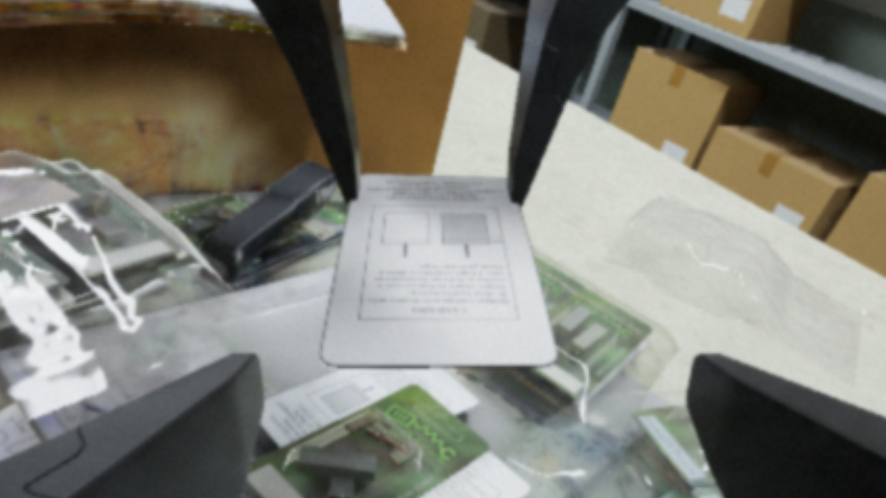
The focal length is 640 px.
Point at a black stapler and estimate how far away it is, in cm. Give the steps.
Pixel: (246, 235)
Endpoints: (257, 200), (298, 261)
Apparent size = √((298 - 257)² + (261 - 200)²) = 73 px
Actual size ≈ 4.5 cm
Depth = focal length · actual size / apparent size = 640 · 4.5 / 73 = 39.5 cm
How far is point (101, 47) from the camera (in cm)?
37.3
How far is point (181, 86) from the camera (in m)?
0.41
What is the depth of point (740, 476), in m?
0.10
